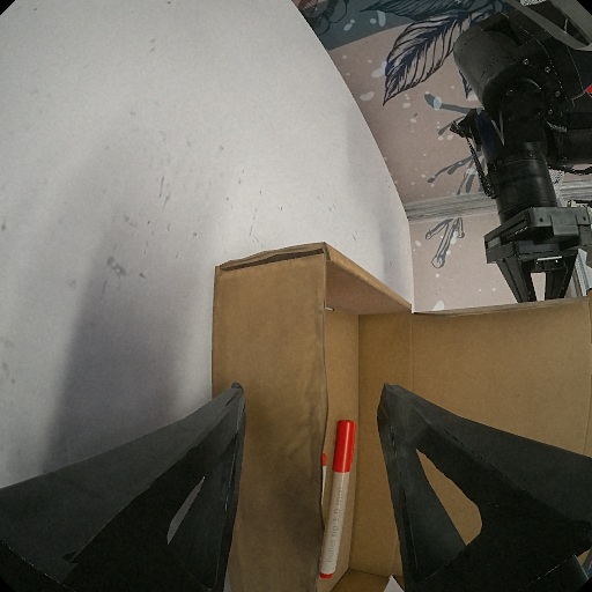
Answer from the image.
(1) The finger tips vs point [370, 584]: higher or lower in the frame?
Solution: higher
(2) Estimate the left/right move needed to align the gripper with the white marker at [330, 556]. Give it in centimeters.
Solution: 2.0 centimeters to the right
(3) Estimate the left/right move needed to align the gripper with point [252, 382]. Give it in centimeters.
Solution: 2.0 centimeters to the left
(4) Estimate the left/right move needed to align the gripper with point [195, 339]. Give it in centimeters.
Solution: 4.3 centimeters to the left
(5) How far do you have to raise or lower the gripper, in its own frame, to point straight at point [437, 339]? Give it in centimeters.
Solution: 3.2 centimeters down
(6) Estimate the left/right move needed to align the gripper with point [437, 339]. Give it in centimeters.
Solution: 10.6 centimeters to the right
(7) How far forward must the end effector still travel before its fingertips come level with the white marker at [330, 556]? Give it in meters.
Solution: about 0.007 meters
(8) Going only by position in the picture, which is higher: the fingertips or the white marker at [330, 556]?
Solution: the fingertips
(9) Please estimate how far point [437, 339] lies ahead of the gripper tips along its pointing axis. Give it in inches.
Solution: about 4.2 inches
